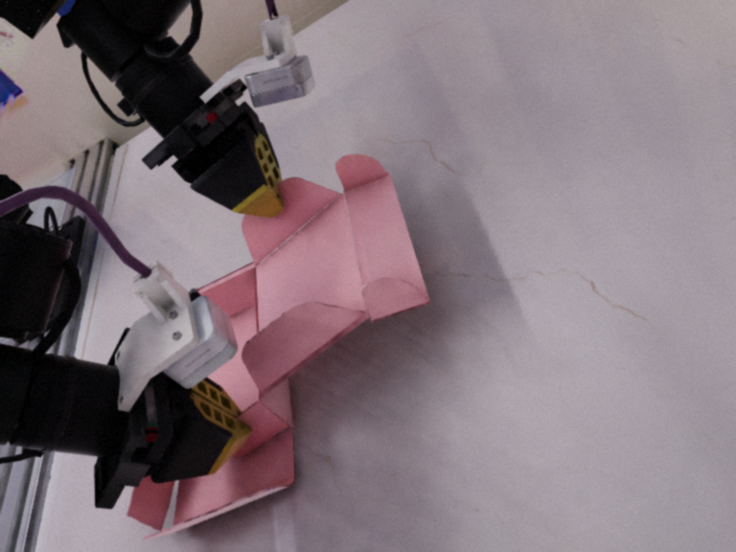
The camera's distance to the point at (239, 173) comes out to 511mm.
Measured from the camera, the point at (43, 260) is 385mm away.
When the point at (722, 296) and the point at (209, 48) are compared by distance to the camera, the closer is the point at (722, 296).
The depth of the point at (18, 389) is 381mm.
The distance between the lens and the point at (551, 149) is 552mm.
